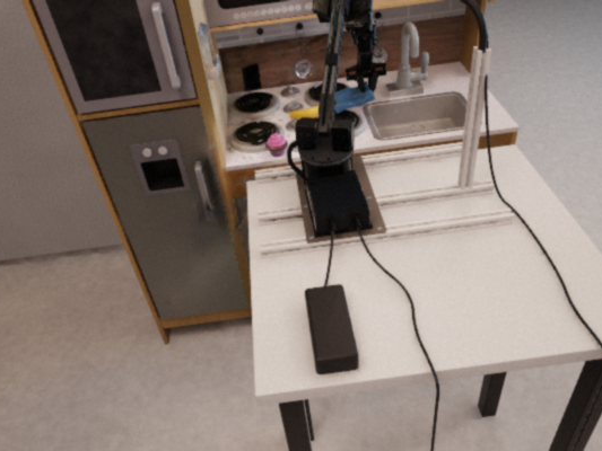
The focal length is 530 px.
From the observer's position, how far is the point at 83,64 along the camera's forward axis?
105.3 cm

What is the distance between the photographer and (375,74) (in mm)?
1312

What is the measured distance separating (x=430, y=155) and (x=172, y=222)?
651 millimetres

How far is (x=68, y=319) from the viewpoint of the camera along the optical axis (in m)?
1.738

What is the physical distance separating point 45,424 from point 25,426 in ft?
0.186

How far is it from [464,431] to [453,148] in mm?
727

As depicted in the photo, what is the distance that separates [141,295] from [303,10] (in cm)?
106.3

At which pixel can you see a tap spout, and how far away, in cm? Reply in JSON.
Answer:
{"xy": [415, 38], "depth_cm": 126.9}

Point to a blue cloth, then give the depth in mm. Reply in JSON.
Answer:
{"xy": [357, 97], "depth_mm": 1348}

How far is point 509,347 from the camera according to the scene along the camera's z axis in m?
0.708

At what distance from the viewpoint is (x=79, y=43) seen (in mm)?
1026

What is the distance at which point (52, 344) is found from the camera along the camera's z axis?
1664 millimetres

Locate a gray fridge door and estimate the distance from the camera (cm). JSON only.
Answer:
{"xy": [145, 180], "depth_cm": 123.7}

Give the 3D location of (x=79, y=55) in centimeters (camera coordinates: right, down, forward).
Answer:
(-43.4, -33.3, 104.2)

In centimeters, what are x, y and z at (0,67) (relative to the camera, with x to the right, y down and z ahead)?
(-85.0, -44.9, 149.9)

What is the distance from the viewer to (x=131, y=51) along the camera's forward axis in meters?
1.046

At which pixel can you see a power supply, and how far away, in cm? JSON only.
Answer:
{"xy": [333, 344], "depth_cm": 69.7}

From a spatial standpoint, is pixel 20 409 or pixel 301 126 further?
pixel 20 409

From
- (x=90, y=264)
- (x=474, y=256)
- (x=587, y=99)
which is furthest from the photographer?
(x=587, y=99)

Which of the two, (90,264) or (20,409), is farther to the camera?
(90,264)

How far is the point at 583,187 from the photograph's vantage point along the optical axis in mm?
2005
